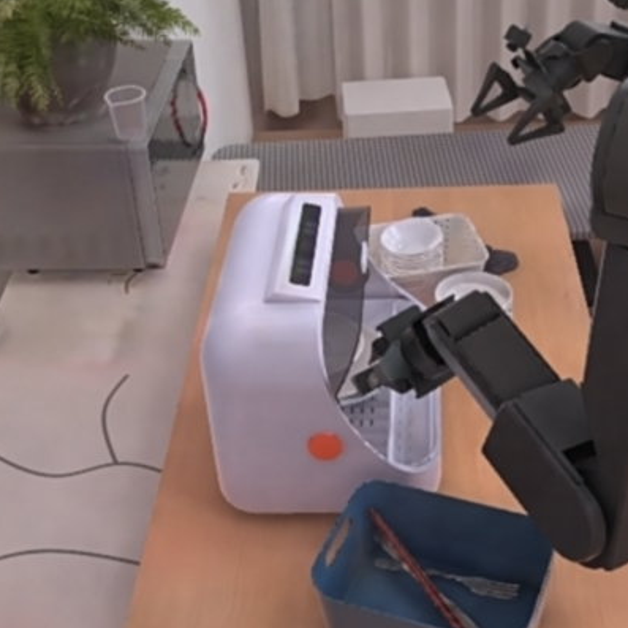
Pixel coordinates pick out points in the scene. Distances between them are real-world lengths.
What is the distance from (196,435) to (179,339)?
0.364 m

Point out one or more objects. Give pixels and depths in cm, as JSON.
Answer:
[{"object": "clear cup", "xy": [125, 121], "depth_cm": 187.7}, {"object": "fern", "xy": [46, 18], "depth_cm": 183.1}, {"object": "white bowl", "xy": [421, 238], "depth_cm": 176.5}, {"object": "white dish dryer", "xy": [283, 442], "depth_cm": 134.2}]

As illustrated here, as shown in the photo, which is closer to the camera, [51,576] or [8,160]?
[51,576]

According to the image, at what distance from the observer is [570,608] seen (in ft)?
4.219

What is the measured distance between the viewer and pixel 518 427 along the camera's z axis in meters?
1.119

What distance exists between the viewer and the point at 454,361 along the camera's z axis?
1226 mm

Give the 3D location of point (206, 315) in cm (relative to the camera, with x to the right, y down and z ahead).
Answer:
(-16.6, 0.1, 179.8)

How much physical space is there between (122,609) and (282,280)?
46.9 centimetres

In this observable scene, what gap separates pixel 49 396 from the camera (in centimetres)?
181.5

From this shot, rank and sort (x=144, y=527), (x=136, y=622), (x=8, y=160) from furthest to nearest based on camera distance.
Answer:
1. (x=8, y=160)
2. (x=144, y=527)
3. (x=136, y=622)

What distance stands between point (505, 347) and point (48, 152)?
99.9 centimetres

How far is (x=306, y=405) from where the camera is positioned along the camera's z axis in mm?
1307

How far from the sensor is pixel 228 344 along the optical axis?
4.235 ft

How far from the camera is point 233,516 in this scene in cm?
144.6

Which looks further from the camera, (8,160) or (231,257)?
(8,160)

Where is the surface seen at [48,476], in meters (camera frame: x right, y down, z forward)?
(-0.372, 0.228, 1.668)

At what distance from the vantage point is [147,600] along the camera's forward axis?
135.1 centimetres
